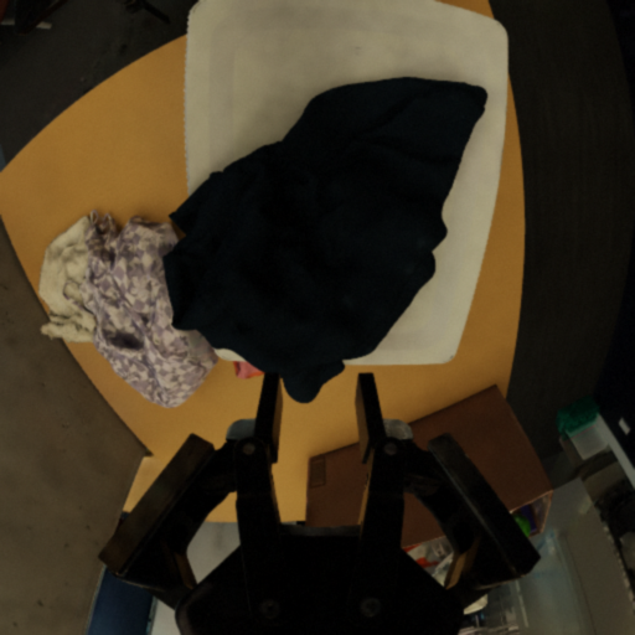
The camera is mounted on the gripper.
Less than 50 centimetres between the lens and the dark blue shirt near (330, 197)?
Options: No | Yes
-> Yes
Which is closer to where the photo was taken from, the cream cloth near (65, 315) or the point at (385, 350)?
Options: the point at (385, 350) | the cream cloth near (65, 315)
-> the point at (385, 350)
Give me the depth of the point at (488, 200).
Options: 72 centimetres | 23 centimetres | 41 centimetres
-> 23 centimetres
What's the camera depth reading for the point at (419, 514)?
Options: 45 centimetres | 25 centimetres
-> 45 centimetres
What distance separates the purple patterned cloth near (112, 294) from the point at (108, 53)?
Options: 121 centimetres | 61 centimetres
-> 121 centimetres
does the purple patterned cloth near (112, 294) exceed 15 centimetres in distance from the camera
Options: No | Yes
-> Yes
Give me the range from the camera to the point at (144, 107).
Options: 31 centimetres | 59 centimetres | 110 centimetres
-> 31 centimetres
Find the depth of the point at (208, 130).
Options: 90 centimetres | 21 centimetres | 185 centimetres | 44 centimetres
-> 21 centimetres
